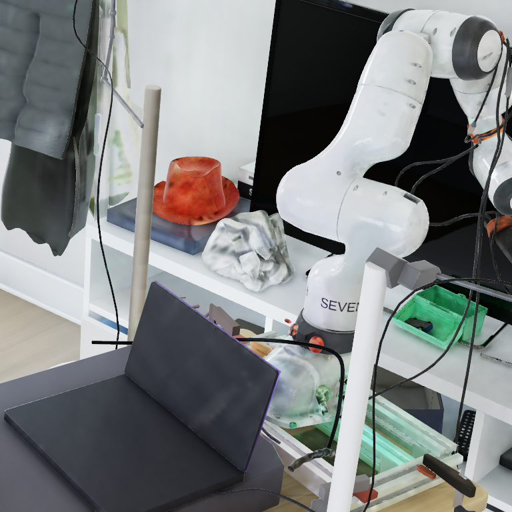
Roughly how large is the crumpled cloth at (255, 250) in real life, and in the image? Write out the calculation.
Actual size ≈ 19.3 cm
Opposite edges: (205, 263), (285, 243)
Apparent size = √((285 - 205)² + (263 - 243)²) = 82 px
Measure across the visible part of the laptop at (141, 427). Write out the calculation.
Actual size ≈ 32.7 cm
Opposite edges: (77, 492), (233, 336)
Apparent size = √((233 - 77)² + (492 - 336)²) = 221 px
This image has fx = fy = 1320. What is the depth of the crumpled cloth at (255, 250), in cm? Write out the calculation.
Depth = focal length × actual size / apparent size = 1320 × 19.3 / 82 = 310.7 cm
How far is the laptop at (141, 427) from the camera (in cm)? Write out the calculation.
Depth = focal length × actual size / apparent size = 1320 × 32.7 / 221 = 195.3 cm
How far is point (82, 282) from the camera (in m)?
3.99
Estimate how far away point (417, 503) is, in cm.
207.8
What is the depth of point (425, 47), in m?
2.10
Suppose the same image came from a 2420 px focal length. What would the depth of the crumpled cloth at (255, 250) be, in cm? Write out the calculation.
Depth = focal length × actual size / apparent size = 2420 × 19.3 / 82 = 569.6 cm
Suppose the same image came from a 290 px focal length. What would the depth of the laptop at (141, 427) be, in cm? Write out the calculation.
Depth = focal length × actual size / apparent size = 290 × 32.7 / 221 = 42.9 cm
